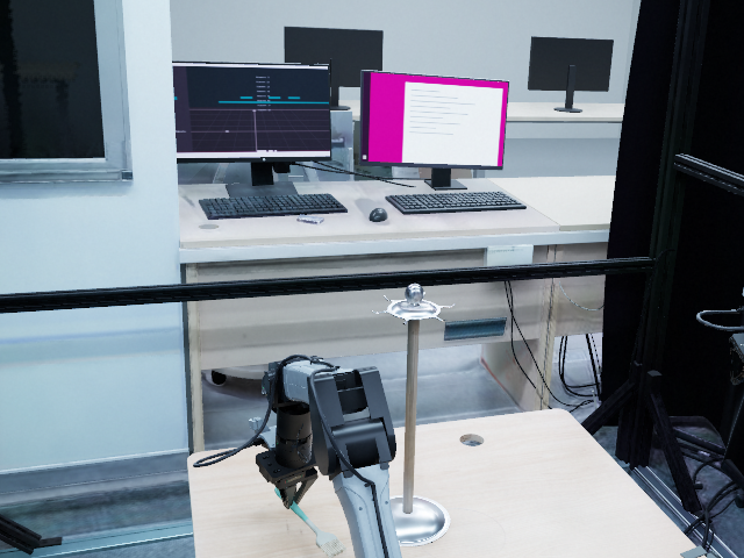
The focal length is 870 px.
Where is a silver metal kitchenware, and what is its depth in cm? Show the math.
Location: (434, 519)
Endpoints: (407, 547), (414, 283)
Size in pixels = sqrt((414 - 407)^2 + (547 - 283)^2) = 264 px
Real size: about 44.2 cm
Distance from the camera = focal length * real size / size in pixels = 870 * 44.2 / 264 = 145.7 cm
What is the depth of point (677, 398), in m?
2.977
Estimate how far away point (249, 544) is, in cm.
139.6
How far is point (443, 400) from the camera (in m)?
3.207
